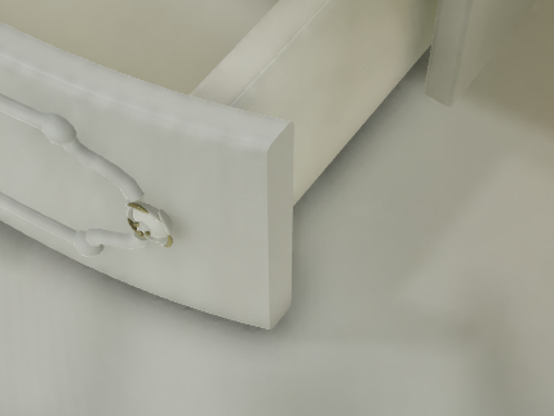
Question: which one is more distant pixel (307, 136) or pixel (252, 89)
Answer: pixel (307, 136)

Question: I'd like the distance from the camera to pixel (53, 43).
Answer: 30.2 centimeters

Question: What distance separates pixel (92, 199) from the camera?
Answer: 24.5 centimeters

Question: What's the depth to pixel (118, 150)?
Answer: 22.4 centimeters

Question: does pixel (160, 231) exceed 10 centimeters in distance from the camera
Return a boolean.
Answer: true

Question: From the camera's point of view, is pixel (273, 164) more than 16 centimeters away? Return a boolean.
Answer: true

